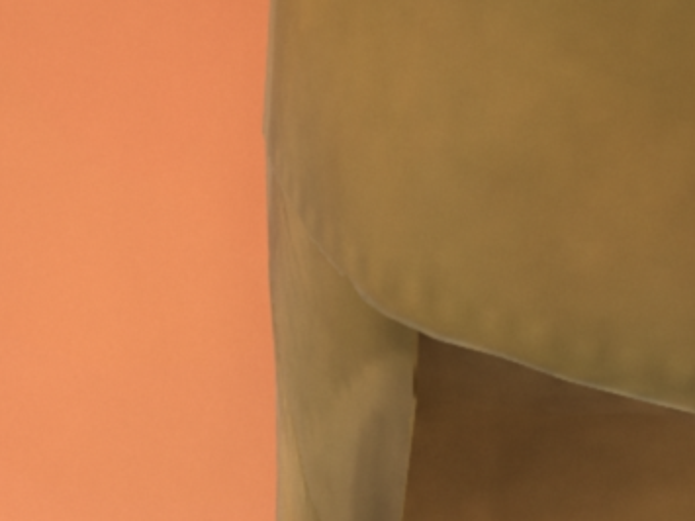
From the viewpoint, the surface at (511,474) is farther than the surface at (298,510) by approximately 1.0 in.
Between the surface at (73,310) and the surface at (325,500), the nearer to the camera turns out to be the surface at (325,500).
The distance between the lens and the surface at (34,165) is 8.5 in.
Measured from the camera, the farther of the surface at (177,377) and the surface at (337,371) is the surface at (177,377).
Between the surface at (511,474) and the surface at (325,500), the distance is 1.7 in.
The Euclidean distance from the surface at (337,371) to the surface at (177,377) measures 4.7 in.
